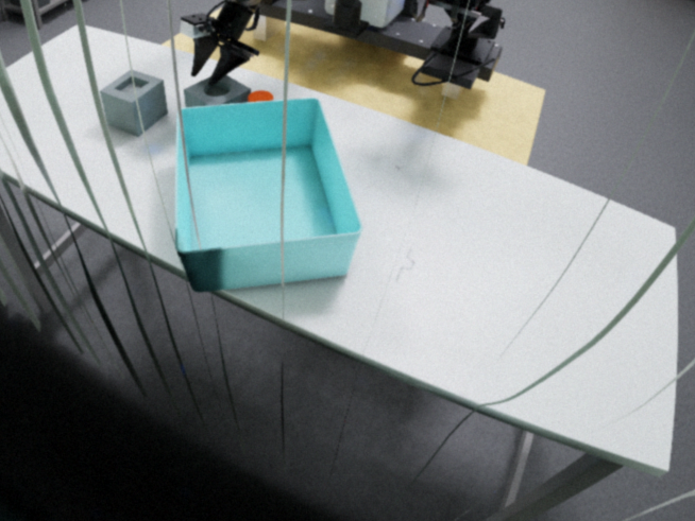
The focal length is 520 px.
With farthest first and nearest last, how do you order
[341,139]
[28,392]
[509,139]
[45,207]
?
[45,207]
[28,392]
[509,139]
[341,139]

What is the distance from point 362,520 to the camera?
1219 millimetres

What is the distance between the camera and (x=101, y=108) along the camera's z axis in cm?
53.6

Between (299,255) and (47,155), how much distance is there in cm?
56.6

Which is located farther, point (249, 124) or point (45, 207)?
point (45, 207)

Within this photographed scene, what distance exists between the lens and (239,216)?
2.635 ft

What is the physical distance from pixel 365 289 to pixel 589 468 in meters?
0.46

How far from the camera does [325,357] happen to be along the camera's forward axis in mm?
1517

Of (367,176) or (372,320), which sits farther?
(367,176)

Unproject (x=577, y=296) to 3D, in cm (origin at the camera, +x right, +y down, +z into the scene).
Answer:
(36.3, 6.1, 76.8)

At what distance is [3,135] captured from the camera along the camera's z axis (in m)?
0.89

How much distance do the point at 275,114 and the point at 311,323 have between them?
1.257 feet

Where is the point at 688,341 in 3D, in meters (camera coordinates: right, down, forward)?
(1.271, 0.326, 1.647)

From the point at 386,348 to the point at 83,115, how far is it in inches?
30.18

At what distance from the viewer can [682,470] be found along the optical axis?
132.5 cm

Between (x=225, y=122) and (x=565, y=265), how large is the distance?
623 millimetres

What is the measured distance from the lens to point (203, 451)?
4.240 feet

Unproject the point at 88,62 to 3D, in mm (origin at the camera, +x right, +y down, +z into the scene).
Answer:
(-282, -211, 486)

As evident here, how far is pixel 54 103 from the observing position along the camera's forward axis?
0.57 meters

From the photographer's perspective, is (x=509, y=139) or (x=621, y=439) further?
(x=509, y=139)

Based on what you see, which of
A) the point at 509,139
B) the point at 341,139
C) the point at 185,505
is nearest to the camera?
the point at 341,139

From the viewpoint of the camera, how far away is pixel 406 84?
3.793 feet

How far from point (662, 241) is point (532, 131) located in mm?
389
